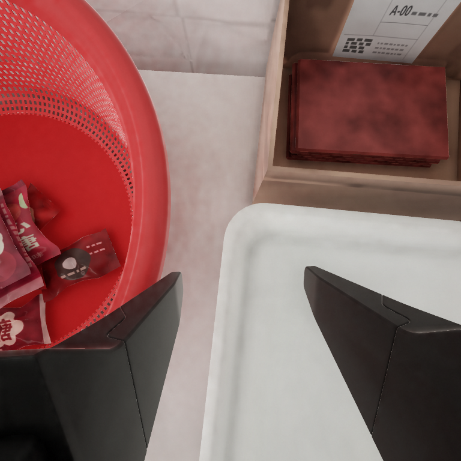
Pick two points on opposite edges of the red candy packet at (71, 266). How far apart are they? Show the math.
Real span ≈ 6.7 cm
Edges: (44, 279), (113, 247)
Apparent span = √((113 - 44)² + (279 - 247)²) = 76 px
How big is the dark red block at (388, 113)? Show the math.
Real span ≈ 14.7 cm
Edges: (287, 108), (447, 117)
Apparent span = √((447 - 287)² + (117 - 108)²) = 160 px
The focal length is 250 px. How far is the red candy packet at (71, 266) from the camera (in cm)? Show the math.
Distance from the camera = focal length · real span / apparent span = 250 · 6.7 / 76 = 22.0 cm
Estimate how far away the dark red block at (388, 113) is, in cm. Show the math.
Distance from the camera = focal length · real span / apparent span = 250 · 14.7 / 160 = 23.0 cm
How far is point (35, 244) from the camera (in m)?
0.21
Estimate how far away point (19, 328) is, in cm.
21.6
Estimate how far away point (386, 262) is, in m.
0.16
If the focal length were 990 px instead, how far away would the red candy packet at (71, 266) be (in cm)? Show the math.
Distance from the camera = focal length · real span / apparent span = 990 · 6.7 / 76 = 87.3 cm
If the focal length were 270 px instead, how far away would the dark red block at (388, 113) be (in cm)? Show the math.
Distance from the camera = focal length · real span / apparent span = 270 · 14.7 / 160 = 24.8 cm
